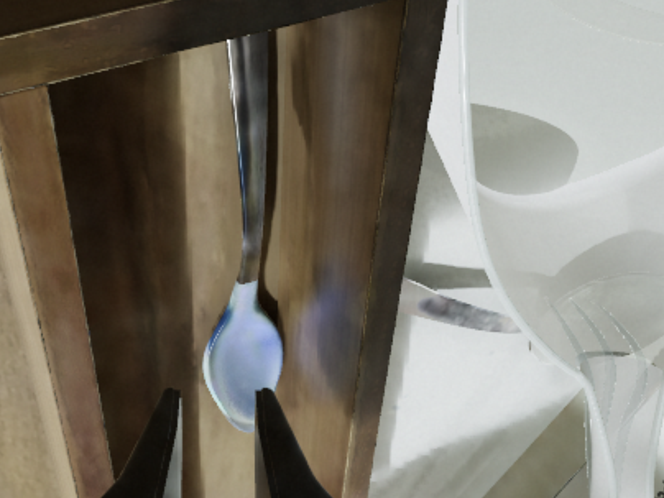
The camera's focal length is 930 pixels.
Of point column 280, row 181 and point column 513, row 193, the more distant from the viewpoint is point column 513, row 193.
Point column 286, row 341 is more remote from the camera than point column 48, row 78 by 5.0 inches.
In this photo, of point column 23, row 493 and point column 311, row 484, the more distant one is point column 23, row 493.
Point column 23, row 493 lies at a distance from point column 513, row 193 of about 6.7 inches.
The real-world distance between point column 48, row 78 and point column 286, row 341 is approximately 5.5 inches.
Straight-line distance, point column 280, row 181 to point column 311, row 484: 4.4 inches.
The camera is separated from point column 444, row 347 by 12.8 inches.
